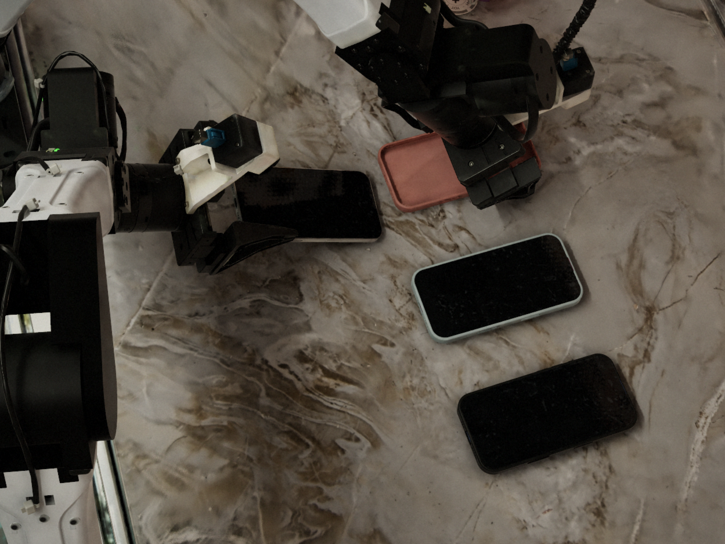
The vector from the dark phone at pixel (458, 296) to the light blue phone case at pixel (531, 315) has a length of 6.8 cm.
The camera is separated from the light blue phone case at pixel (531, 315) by 103.1 cm.
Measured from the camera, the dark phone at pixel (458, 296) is 103.5 cm away.
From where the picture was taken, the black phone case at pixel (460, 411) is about 98.9 cm away.
